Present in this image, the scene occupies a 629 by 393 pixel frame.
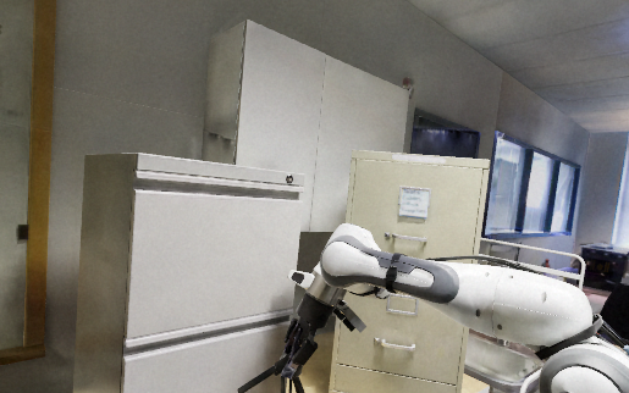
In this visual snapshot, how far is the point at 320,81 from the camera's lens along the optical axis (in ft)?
5.087

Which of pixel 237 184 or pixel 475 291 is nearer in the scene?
pixel 475 291

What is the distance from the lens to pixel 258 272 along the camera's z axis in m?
0.819

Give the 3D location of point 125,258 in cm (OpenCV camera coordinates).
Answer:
(-34.8, 11.4, 66.8)

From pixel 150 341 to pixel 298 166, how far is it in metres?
0.959

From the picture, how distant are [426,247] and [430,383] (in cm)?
40.0

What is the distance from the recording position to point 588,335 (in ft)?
1.506

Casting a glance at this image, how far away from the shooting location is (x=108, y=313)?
0.746 meters

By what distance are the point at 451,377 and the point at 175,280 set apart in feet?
2.672

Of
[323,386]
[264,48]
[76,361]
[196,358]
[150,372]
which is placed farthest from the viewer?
[264,48]

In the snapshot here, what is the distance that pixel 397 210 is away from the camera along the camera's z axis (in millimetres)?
1038

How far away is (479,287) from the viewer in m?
0.536

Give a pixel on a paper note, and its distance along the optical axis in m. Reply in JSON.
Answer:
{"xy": [413, 201], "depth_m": 1.024}

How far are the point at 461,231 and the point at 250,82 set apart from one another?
2.907 feet

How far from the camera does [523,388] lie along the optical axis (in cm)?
119.5

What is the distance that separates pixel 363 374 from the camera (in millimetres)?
1061

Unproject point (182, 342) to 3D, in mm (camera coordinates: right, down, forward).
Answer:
(-267, 296, 725)

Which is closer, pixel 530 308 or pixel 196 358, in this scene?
pixel 530 308
